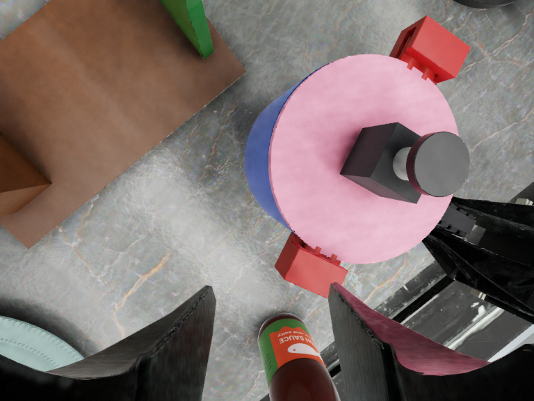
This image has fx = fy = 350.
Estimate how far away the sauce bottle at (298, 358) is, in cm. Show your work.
Actual span ≈ 4.9 cm
Opposite edges: (263, 367), (319, 354)
Span in the image = sqrt((319 - 263)^2 + (367 - 354)^2) = 57 px
Distance = focal length * actual span / span in the image = 350 * 4.9 / 57 = 30.1 cm
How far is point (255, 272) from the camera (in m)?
0.328
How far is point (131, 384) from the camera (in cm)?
6.7
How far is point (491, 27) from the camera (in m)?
0.314
